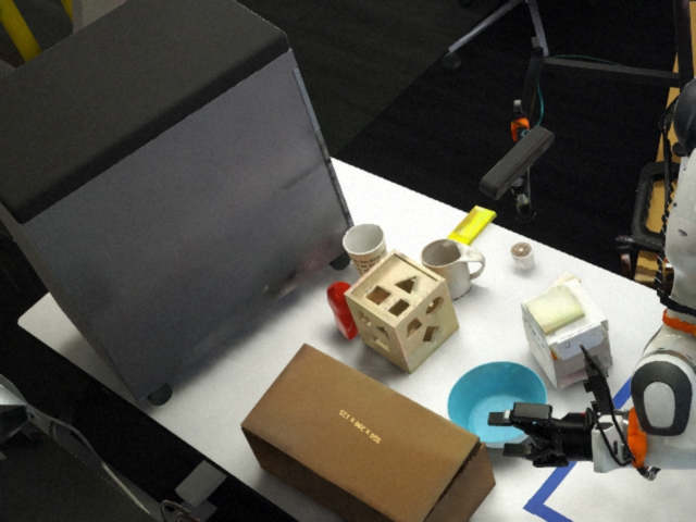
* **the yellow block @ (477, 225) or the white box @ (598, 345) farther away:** The yellow block.
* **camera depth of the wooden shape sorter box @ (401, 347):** 2.1 m.
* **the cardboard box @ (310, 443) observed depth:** 2.0 m.
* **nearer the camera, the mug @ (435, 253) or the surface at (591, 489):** The surface at (591, 489).
